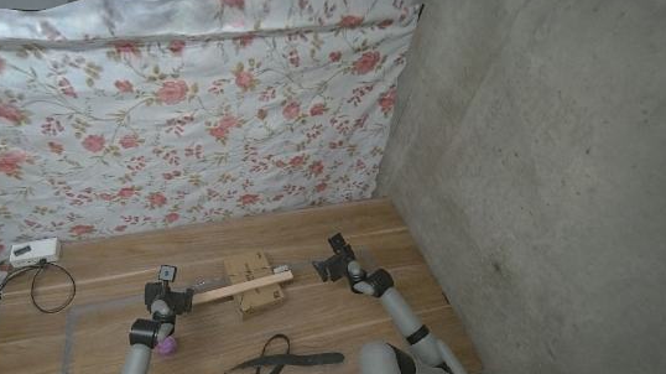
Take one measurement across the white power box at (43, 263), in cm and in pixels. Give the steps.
True size ≈ 21.4 cm
Edges: (32, 300), (51, 237)
Apparent size = √((51 − 32)² + (300 − 237)²) = 66 px
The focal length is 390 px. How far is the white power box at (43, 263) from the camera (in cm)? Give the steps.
Distance = focal length × true size / apparent size = 390 × 21.4 / 66 = 126.5 cm
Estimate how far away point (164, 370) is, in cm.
116.4
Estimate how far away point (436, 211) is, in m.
1.432
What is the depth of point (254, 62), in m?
1.109
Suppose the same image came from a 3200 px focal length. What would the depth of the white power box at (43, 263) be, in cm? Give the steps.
Distance = focal length × true size / apparent size = 3200 × 21.4 / 66 = 1037.6 cm
